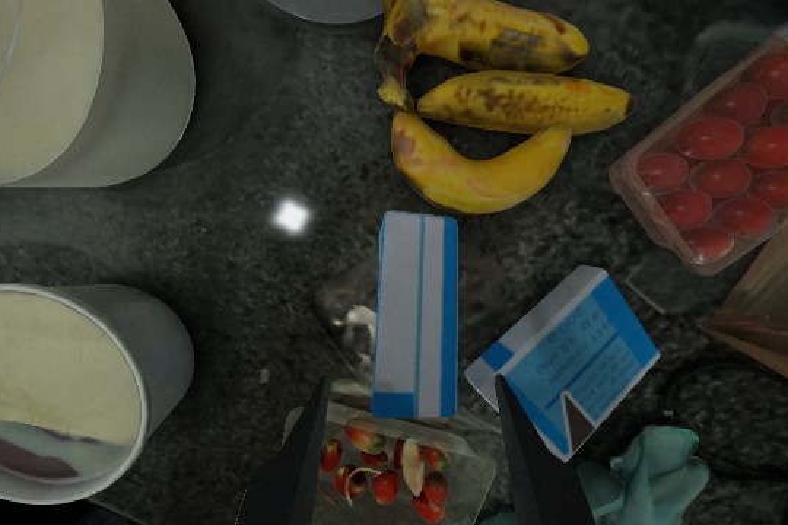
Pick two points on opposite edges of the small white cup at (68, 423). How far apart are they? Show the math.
True span ≈ 13.2 cm
Edge pixels: (68, 285), (68, 501)
Apparent span = 501 − 285 = 216 px
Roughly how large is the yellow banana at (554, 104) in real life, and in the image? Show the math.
True span ≈ 12.9 cm
Edge pixels: (426, 93), (631, 112)
Apparent span = √((631 − 426)² + (112 − 93)²) = 206 px
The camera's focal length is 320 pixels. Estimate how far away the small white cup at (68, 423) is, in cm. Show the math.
Depth = focal length × true span ÷ apparent span = 320 × 13.2 ÷ 216 = 19.6 cm
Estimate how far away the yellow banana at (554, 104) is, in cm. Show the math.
Depth = focal length × true span ÷ apparent span = 320 × 12.9 ÷ 206 = 20.0 cm
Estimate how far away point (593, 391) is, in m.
0.211
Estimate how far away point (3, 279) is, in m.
0.243
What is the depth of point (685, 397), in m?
0.258
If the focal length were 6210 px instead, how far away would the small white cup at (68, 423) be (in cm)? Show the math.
Depth = focal length × true span ÷ apparent span = 6210 × 13.2 ÷ 216 = 379.5 cm
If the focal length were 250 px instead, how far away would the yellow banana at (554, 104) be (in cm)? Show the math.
Depth = focal length × true span ÷ apparent span = 250 × 12.9 ÷ 206 = 15.7 cm
